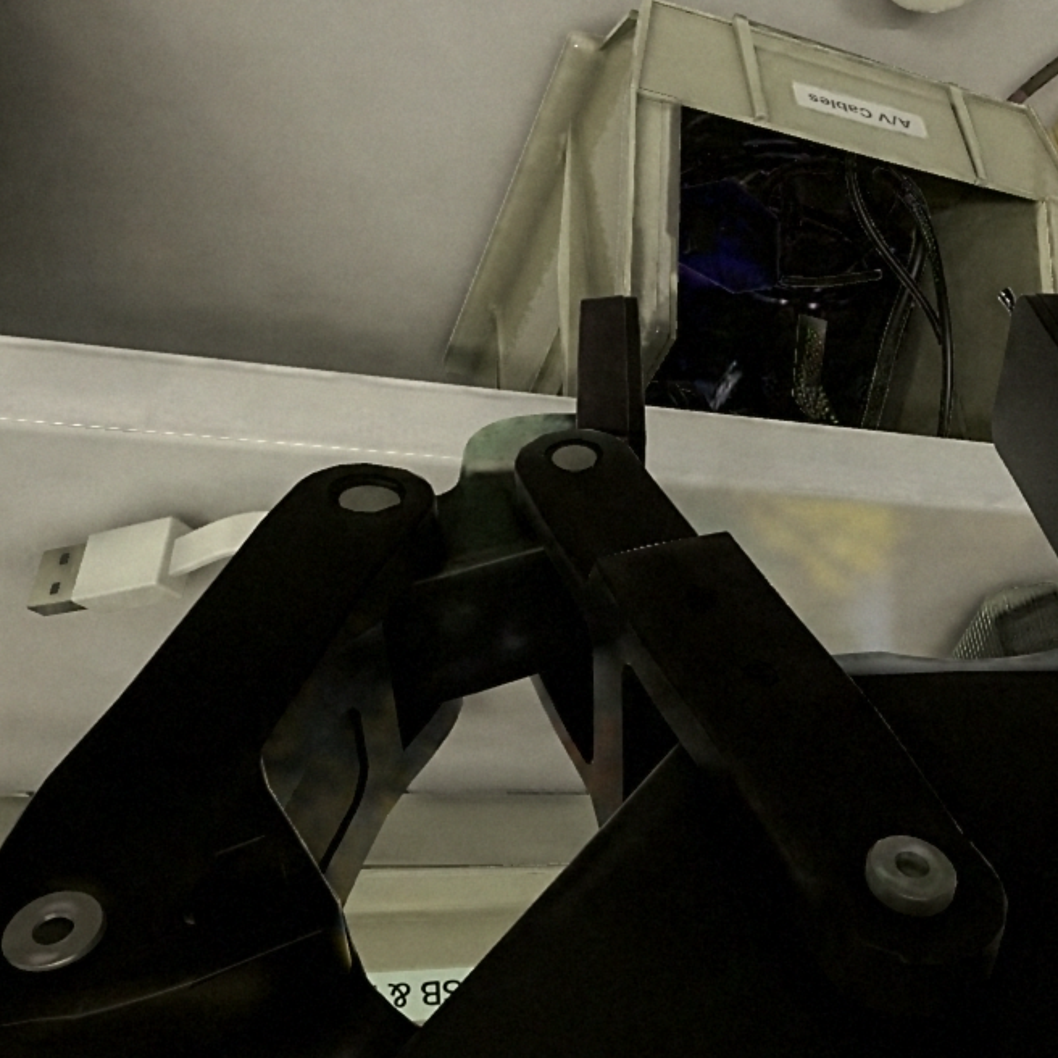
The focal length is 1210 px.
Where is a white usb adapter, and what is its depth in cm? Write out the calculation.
Position in the image: (107, 586)
Endpoints: (140, 522), (155, 602)
Size in the image = sqrt((155 - 140)^2 + (602 - 522)^2) = 81 px
Physical size: about 1.5 cm
Distance from the camera = focal length * physical size / size in the image = 1210 * 1.5 / 81 = 22.4 cm
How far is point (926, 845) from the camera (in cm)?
6.9
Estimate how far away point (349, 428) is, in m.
0.213
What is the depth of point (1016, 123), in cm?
51.9
